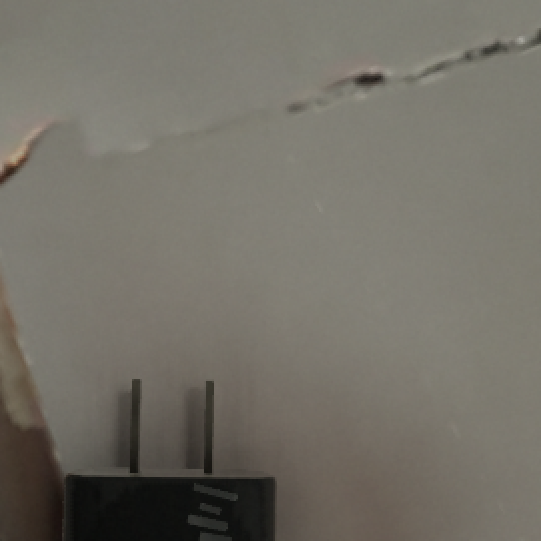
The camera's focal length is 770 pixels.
<question>Give the depth of the point at 227,513 relative to the camera.
1: 5.8 centimeters
2: 1.4 centimeters
3: 2.8 centimeters
4: 12.0 centimeters</question>
<answer>4</answer>
<question>Quick sanity check: the point at 85,485 more than 20 centimeters out from the camera?
1: Yes
2: No</question>
<answer>2</answer>
<question>Quick check: how far is the point at 91,535 from the point at 85,485?</question>
<answer>0.8 centimeters</answer>
<question>How far away does the point at 173,487 sit from the point where this was shot?
1: 21.4 centimeters
2: 11.9 centimeters
3: 6.7 centimeters</question>
<answer>2</answer>
<question>From the camera, how far is the point at 91,535?
1: 24.8 centimeters
2: 11.7 centimeters</question>
<answer>2</answer>
